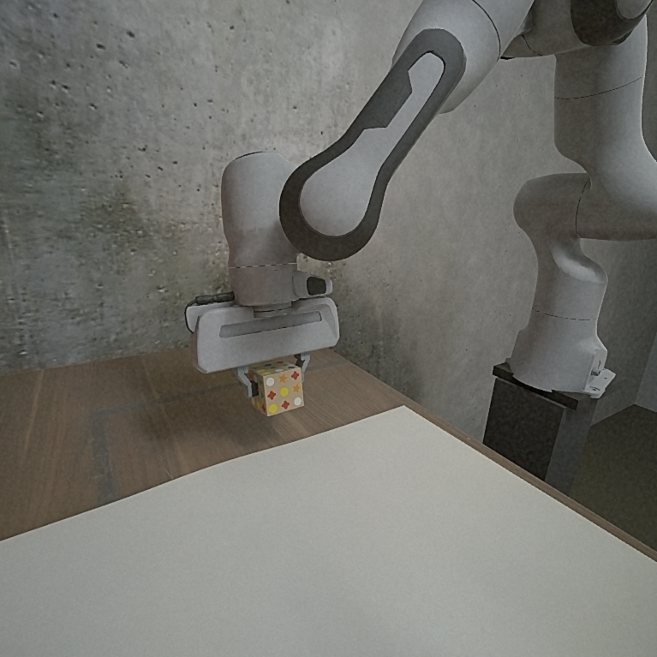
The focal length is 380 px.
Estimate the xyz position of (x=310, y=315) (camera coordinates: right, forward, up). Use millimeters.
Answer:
(-25, 523, 17)

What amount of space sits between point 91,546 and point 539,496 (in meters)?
0.480

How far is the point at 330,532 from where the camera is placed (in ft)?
1.275

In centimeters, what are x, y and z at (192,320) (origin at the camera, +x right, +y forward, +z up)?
(-16.0, 45.0, 0.9)

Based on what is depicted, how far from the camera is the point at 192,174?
0.787 metres

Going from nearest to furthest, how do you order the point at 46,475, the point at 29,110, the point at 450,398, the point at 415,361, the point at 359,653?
the point at 359,653, the point at 46,475, the point at 29,110, the point at 415,361, the point at 450,398

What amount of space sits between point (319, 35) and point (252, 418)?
32.56 inches

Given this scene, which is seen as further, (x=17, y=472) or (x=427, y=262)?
(x=427, y=262)

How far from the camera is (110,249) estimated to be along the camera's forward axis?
0.747 meters

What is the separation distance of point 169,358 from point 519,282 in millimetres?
1309

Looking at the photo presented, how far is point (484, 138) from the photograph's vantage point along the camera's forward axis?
1.191 metres

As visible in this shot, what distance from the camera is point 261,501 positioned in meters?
0.423

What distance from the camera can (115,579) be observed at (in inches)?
13.00

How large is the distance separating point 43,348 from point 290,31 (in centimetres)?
81.5

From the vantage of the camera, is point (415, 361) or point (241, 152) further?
point (415, 361)

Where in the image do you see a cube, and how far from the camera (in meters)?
[271, 387], 0.489 meters

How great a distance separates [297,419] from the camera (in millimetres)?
611

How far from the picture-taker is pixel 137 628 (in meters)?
0.294
